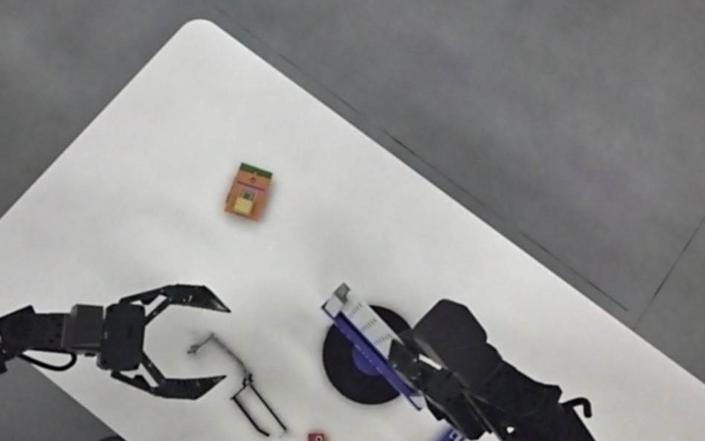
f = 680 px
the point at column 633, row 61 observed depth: 215.5 cm
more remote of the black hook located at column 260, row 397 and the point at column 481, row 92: The point at column 481, row 92
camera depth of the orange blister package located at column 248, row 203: 105.5 cm
